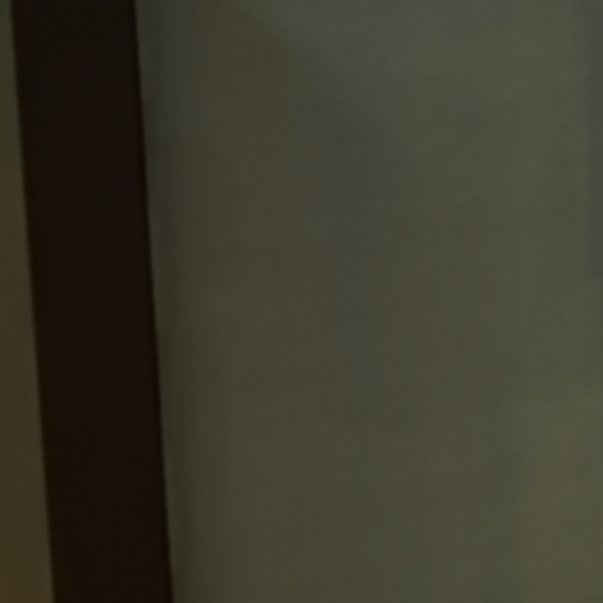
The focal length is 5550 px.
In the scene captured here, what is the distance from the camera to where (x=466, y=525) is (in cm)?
75.8

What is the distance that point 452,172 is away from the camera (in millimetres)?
737

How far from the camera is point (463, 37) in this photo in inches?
28.74

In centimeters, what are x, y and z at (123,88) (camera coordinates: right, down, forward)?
(-2.2, -2.6, 68.8)

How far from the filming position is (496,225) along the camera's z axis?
74.2 cm

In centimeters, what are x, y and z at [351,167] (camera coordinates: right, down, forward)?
(0.7, -1.8, 73.1)

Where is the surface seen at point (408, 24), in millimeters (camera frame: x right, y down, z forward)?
(14, -36, 726)

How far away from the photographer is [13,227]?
2.286ft

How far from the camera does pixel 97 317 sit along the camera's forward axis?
69.8cm

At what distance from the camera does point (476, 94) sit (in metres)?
0.734

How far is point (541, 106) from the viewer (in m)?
0.738

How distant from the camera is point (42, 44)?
682 mm
